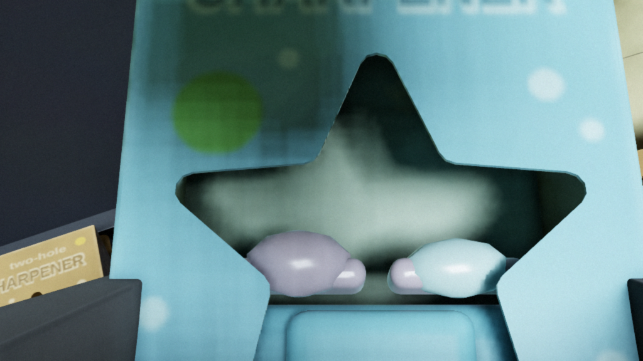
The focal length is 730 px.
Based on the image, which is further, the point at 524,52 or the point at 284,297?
the point at 284,297

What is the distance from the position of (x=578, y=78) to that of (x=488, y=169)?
31 millimetres

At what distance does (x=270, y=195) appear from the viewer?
102mm

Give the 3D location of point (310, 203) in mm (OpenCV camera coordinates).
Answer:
(-2, 3, 101)

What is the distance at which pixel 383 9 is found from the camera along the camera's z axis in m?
0.076

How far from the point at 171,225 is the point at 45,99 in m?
0.252

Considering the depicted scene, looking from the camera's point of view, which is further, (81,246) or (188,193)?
(81,246)

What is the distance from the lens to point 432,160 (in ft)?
0.340

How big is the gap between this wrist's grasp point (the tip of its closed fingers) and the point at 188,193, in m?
0.033

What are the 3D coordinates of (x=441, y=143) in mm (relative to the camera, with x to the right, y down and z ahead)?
(12, -4, 71)

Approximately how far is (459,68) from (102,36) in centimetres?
24.1

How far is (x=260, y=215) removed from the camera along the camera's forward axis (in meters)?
0.101

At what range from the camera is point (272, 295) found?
97mm

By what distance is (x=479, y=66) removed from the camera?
7.4 centimetres

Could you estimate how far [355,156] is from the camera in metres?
0.104

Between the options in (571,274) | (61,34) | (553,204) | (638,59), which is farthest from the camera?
(61,34)

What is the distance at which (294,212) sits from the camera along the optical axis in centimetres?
10.1

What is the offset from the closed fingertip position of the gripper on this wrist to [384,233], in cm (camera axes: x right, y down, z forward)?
(0.3, -0.8, 1.6)

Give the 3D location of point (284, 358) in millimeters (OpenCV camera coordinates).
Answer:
(-4, 17, 71)

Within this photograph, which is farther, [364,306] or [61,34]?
[61,34]

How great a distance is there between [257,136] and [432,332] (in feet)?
0.083

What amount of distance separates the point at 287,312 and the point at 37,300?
2.6 cm

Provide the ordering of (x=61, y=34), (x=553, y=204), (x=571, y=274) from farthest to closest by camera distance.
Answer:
(x=61, y=34) > (x=553, y=204) > (x=571, y=274)

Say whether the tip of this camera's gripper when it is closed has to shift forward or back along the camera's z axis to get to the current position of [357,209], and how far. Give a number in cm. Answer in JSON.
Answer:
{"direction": "forward", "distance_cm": 1.7}

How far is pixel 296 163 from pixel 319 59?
0.012m

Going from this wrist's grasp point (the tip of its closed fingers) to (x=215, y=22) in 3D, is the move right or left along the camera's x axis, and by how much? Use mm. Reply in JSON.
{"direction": "left", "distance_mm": 17}

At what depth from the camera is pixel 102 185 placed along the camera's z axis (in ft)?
1.103
